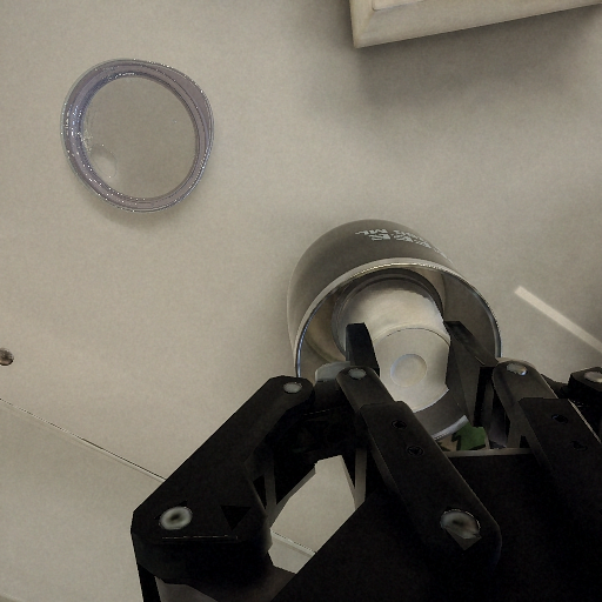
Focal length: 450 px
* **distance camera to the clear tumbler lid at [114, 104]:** 9.5 in
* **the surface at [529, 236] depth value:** 10.7 in
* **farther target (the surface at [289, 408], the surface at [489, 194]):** the surface at [489, 194]
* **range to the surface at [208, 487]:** 3.3 in
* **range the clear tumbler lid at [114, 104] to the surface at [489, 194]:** 8.6 in
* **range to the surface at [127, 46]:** 9.5 in
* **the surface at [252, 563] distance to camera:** 2.9 in
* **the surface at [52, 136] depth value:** 10.0 in
